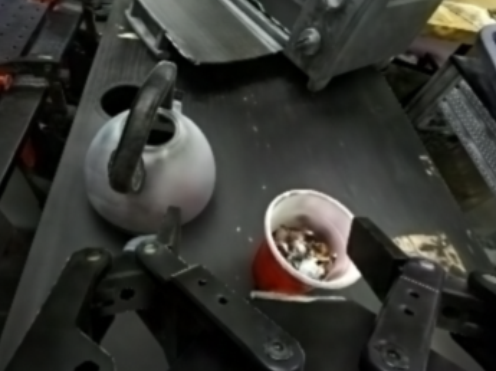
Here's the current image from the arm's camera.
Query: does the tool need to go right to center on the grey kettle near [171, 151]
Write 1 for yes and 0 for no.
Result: 0
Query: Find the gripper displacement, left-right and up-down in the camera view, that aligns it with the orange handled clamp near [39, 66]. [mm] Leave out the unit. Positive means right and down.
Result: -237, -83
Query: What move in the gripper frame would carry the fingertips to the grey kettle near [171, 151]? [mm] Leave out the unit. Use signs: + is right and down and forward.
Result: -63, -10, 107
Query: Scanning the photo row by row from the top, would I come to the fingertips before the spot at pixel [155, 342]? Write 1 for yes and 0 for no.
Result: 1
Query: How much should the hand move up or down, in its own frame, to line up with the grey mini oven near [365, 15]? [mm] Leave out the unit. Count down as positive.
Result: -146
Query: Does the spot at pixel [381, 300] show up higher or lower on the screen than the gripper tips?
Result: lower
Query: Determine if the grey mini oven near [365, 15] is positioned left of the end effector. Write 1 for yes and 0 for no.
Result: 0
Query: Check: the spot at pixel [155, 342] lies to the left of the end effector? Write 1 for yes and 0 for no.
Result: 1
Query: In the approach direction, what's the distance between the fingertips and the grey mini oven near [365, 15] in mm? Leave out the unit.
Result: 286
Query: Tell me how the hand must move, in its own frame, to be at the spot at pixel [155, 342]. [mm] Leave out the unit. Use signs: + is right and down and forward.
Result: -74, 140, 48
